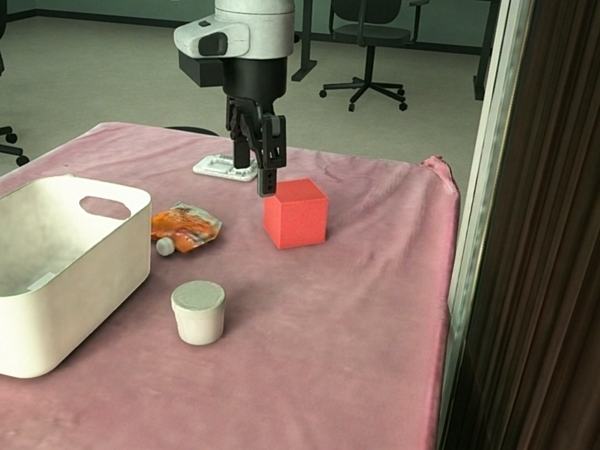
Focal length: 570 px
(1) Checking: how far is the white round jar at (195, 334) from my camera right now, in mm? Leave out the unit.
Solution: 596
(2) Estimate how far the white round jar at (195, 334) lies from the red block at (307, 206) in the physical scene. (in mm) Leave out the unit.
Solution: 253
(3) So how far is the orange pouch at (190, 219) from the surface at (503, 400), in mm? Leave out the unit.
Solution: 457
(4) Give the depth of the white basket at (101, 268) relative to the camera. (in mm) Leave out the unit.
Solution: 592
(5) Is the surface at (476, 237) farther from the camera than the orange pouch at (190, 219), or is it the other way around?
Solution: orange pouch at (190, 219)
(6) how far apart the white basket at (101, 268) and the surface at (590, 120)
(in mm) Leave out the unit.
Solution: 466
